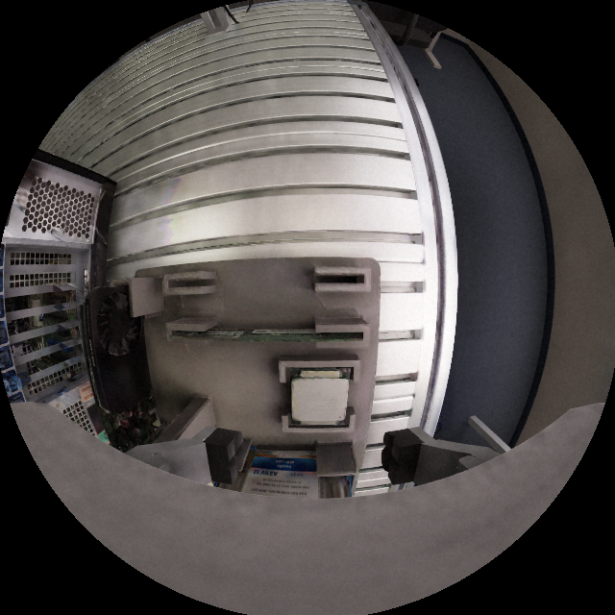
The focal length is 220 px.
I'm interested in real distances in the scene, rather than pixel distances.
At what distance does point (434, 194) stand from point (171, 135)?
0.279 meters

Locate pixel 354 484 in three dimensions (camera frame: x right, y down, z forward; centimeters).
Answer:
(3.9, 14.7, 13.4)

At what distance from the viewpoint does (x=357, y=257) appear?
0.160 meters

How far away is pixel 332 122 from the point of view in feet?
0.475

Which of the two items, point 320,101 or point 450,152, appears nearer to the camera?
point 320,101

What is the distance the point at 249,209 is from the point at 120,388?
0.171 meters

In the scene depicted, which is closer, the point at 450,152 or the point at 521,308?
the point at 450,152

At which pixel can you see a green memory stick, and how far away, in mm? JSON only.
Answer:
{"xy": [283, 336], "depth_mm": 138}

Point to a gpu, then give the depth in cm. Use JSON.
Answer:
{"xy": [119, 415], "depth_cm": 10.9}

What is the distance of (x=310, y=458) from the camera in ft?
0.516

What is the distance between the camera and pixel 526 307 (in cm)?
96.5

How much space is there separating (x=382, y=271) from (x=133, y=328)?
20.4 cm

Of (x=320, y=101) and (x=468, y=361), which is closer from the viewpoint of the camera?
(x=320, y=101)

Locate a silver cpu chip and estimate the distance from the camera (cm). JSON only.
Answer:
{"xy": [317, 385], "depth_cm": 14.9}

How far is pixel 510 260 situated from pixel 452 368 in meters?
0.816

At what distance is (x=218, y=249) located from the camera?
162 millimetres

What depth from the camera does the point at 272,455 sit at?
16.1 centimetres

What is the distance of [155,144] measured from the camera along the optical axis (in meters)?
0.148

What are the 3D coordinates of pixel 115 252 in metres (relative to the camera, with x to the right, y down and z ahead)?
(-0.209, -0.060, 0.164)

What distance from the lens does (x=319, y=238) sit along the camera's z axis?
0.562ft
